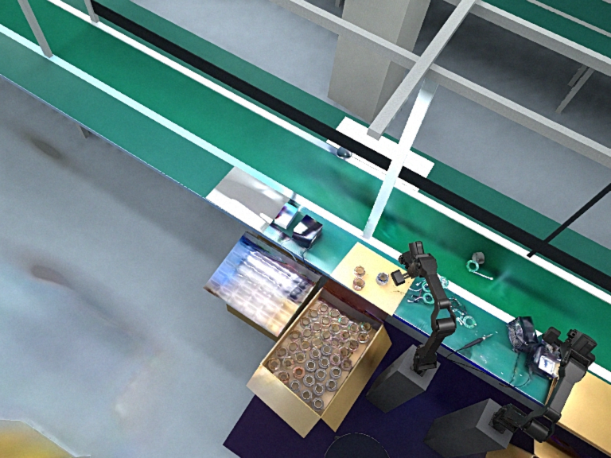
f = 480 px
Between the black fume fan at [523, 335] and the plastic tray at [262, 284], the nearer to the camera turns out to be the black fume fan.
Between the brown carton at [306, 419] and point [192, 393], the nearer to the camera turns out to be the brown carton at [306, 419].
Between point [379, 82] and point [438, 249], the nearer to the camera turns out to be point [438, 249].
